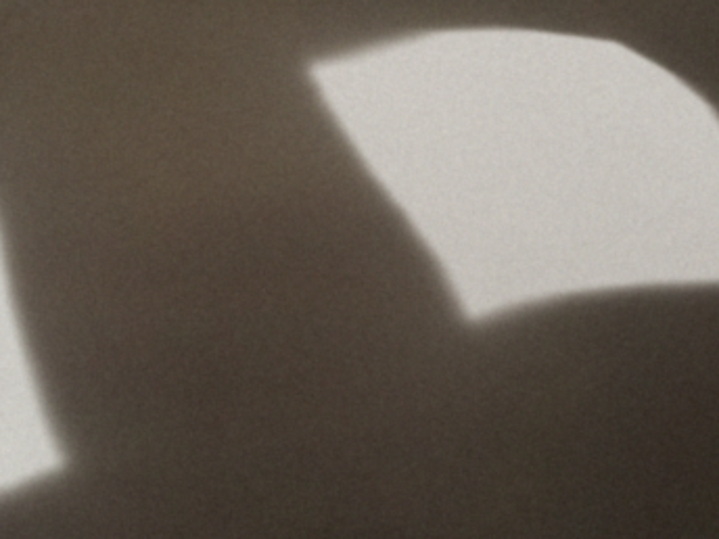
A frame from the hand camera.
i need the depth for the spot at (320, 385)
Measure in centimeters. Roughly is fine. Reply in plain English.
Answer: Approximately 13 centimetres.
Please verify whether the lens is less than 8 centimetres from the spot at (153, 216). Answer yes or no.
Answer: no
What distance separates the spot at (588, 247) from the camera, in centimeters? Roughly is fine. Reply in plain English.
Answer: That's 13 centimetres.
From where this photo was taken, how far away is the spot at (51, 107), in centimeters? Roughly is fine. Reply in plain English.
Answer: Roughly 13 centimetres from the viewpoint.
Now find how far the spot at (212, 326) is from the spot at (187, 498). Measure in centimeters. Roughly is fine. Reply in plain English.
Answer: 1 centimetre or so.
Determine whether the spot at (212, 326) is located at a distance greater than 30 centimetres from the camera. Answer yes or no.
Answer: no
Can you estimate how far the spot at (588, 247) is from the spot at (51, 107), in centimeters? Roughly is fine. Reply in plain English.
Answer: The distance is about 3 centimetres.
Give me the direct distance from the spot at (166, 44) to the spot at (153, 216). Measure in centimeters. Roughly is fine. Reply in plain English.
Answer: ~1 centimetre
